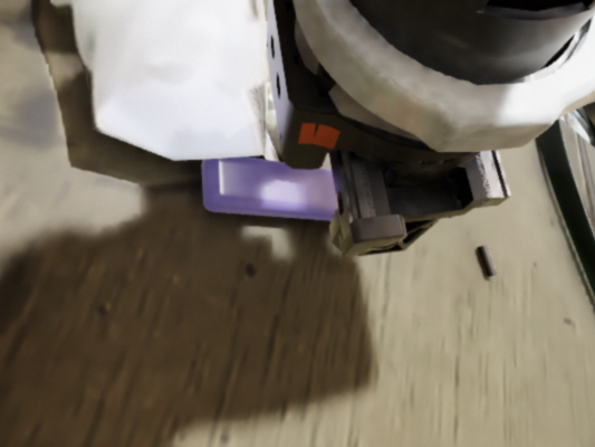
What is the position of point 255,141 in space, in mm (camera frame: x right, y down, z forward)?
(-16, -31, 171)

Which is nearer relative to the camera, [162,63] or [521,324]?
[162,63]

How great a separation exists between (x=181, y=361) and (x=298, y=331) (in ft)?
0.150

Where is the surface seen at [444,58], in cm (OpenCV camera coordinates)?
(2.3, -2.6, 6.9)

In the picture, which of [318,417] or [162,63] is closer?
[162,63]

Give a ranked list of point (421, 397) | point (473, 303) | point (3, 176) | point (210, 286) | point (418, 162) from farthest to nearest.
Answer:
1. point (473, 303)
2. point (421, 397)
3. point (210, 286)
4. point (3, 176)
5. point (418, 162)

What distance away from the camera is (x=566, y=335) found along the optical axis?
0.862 ft

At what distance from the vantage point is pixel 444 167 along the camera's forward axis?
0.100m

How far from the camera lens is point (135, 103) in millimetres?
144

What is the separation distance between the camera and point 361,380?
181mm

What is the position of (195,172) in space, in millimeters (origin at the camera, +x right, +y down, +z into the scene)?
(-38, -19, 173)

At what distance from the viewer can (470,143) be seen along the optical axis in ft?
0.243

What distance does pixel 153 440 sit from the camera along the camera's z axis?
138mm

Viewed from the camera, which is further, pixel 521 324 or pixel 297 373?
pixel 521 324

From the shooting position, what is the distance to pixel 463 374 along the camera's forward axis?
0.692ft

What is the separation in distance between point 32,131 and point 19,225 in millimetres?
32

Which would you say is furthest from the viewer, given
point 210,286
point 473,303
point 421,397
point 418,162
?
point 473,303

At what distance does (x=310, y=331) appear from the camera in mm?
177

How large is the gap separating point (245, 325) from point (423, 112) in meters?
0.115

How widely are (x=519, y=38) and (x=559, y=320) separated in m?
0.251

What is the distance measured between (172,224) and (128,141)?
0.032m

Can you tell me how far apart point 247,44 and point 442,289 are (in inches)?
5.70

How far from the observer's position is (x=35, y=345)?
0.131 m
